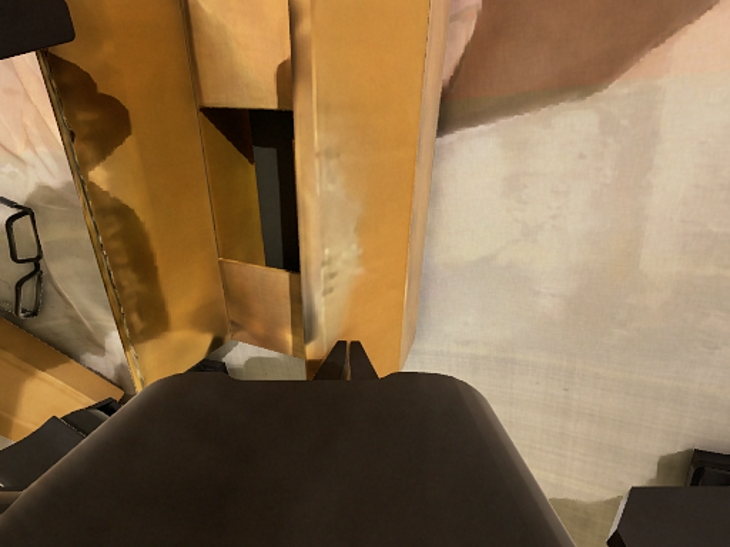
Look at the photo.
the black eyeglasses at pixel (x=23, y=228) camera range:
33.2 cm
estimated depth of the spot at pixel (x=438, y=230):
21.6 cm
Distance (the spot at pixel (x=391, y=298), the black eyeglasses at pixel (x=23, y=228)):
36.8 cm
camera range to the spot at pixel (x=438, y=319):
24.2 cm
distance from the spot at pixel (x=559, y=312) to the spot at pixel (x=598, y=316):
1.9 cm
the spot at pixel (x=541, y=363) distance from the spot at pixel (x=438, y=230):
10.7 cm
